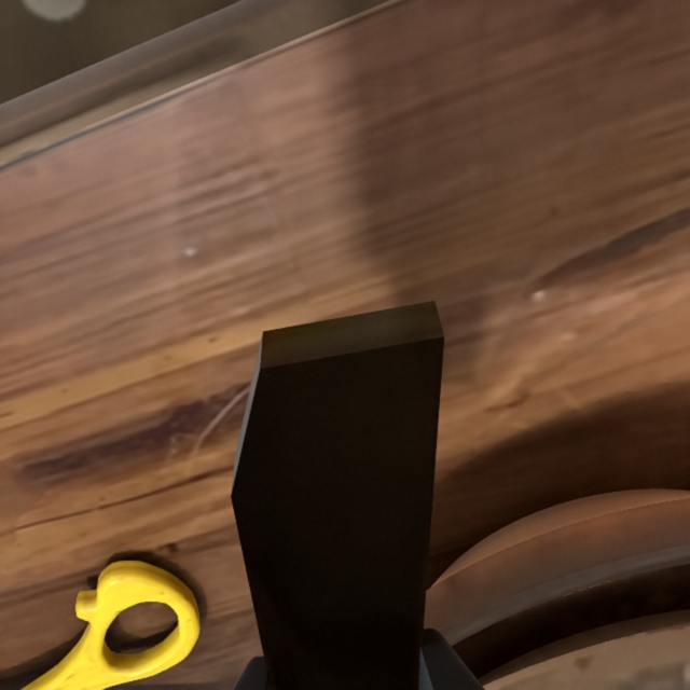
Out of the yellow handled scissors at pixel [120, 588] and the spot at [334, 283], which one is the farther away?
The yellow handled scissors at pixel [120, 588]
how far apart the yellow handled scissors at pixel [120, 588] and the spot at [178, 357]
Around 87 millimeters
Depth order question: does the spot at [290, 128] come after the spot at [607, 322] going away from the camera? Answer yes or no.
No
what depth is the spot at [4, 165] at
Around 156 millimeters
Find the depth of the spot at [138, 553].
Around 233 millimeters
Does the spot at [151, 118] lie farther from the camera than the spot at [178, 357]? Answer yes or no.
No
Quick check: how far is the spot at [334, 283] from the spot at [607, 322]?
Around 76 millimeters
